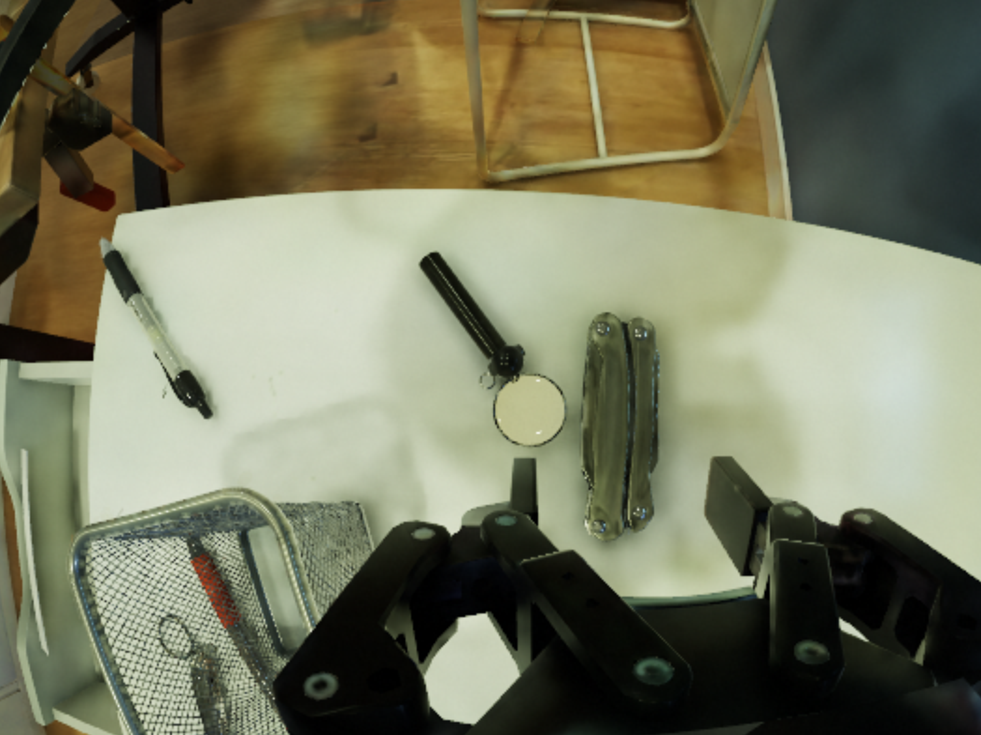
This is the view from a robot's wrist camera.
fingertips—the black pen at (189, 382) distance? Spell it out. Two hundred sixteen millimetres.
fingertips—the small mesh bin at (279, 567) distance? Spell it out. One hundred seventy-eight millimetres.
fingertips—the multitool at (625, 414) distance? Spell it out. Sixty-three millimetres.
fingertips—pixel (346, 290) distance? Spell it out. One hundred sixty-three millimetres.
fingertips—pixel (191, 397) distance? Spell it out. Two hundred twelve millimetres.
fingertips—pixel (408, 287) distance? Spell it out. One hundred forty-two millimetres.
